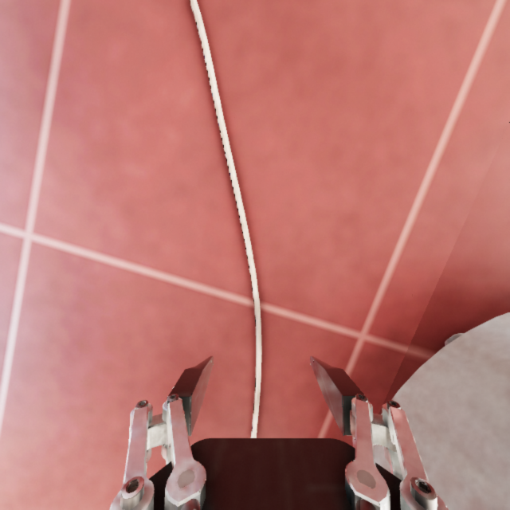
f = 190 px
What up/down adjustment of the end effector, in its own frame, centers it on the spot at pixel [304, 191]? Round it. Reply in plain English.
In the gripper frame, the vertical correction needed to align with the spot at pixel [304, 191] is 16 centimeters up.
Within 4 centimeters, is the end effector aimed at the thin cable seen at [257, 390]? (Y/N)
N
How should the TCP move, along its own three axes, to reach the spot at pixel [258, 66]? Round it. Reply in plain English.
To touch the spot at pixel [258, 66], the robot must shift its gripper 0 centimeters to the left, 28 centimeters up and 1 centimeter forward.
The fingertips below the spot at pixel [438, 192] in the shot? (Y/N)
Y.
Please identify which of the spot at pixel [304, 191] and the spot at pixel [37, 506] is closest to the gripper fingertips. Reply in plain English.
Measured against the spot at pixel [304, 191] and the spot at pixel [37, 506], the gripper tips sit closer to the spot at pixel [304, 191].
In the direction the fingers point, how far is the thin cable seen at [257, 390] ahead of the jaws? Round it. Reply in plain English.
In the pointing direction, the distance still to close between the jaws and the thin cable seen at [257, 390] is 7 centimeters.
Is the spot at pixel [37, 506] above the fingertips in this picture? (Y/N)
N.
